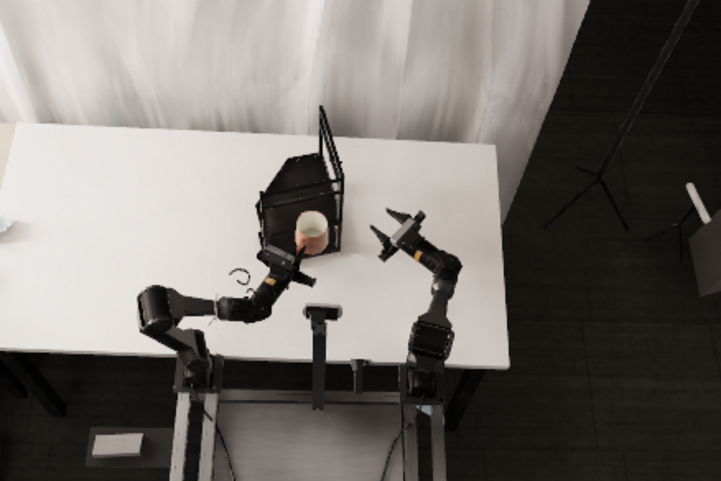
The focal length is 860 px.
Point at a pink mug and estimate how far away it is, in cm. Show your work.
Location: (313, 239)
Edge pixels: (311, 211), (311, 253)
Apparent size = 253 − 211 = 42 px
Real size ≈ 11.0 cm
Distance = focal length × real size / apparent size = 860 × 11.0 / 42 = 225.2 cm
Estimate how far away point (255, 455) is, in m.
2.243
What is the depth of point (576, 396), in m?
3.144
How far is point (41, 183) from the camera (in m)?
2.553
